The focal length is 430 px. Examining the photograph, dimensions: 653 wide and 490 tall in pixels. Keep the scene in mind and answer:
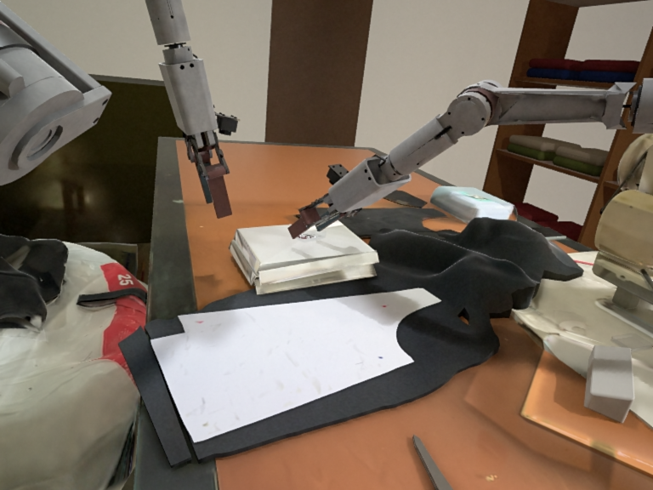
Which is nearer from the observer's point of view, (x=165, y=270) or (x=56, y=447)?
(x=56, y=447)

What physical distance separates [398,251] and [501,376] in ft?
1.126

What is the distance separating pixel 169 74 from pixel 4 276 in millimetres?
376

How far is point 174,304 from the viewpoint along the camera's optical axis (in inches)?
24.17

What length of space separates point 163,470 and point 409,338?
34.0 centimetres

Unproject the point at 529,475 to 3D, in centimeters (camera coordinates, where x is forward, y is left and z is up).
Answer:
(40.5, -19.0, -21.7)

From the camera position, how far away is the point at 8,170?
222 millimetres

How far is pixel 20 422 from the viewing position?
0.534 m

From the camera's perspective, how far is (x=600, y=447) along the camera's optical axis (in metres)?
0.447

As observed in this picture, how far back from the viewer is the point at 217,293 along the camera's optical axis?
0.657 meters

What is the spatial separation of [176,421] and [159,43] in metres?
0.419

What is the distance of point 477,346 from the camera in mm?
574

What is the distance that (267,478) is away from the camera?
0.373 m

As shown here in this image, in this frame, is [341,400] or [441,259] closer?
[341,400]

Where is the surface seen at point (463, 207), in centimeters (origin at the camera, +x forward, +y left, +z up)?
(114.0, -36.3, 9.8)

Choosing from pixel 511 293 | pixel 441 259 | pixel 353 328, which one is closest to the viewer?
pixel 353 328

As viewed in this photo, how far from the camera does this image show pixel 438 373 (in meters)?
0.523
